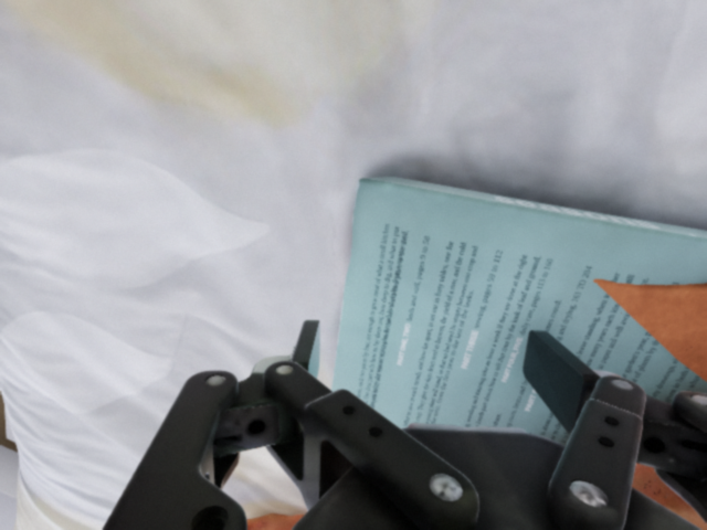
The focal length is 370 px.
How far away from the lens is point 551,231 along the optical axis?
0.524 ft

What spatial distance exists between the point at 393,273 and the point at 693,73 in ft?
0.45

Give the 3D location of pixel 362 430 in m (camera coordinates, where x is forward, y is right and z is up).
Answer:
(0.080, 0.002, -0.036)

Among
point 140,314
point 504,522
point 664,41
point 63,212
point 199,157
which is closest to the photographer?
point 504,522

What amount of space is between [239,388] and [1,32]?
0.21 meters

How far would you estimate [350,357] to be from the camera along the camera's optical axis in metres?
0.21

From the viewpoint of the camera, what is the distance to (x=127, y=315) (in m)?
0.25

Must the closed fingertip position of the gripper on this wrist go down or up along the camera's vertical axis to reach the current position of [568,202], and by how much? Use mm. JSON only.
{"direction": "up", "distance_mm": 61}

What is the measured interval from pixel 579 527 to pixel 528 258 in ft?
0.40

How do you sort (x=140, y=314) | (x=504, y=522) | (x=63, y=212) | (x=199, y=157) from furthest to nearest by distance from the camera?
(x=140, y=314), (x=63, y=212), (x=199, y=157), (x=504, y=522)

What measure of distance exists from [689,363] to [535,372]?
83 mm

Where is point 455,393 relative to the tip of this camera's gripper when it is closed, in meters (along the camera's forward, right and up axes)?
(0.035, 0.027, -0.040)

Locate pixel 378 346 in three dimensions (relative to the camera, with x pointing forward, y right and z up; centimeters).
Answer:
(20.4, 1.4, -4.5)

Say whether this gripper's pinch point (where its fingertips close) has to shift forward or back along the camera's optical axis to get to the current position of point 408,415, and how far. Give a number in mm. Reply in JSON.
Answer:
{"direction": "forward", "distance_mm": 49}

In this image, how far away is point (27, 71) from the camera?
182 mm

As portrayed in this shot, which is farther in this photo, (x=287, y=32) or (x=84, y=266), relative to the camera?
(x=84, y=266)

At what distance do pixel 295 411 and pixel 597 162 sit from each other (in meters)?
0.16

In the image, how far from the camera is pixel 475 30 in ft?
0.45

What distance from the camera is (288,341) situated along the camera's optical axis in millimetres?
246

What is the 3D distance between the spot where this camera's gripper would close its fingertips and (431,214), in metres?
0.05

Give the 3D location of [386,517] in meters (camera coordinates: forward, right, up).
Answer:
(0.068, 0.006, -0.046)

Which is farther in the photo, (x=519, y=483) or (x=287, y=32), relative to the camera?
(x=287, y=32)

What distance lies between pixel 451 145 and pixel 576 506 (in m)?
0.14

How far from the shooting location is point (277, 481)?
1.081 ft

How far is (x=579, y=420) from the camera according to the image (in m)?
0.09

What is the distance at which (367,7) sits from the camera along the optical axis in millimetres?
136

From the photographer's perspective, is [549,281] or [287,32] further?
[549,281]
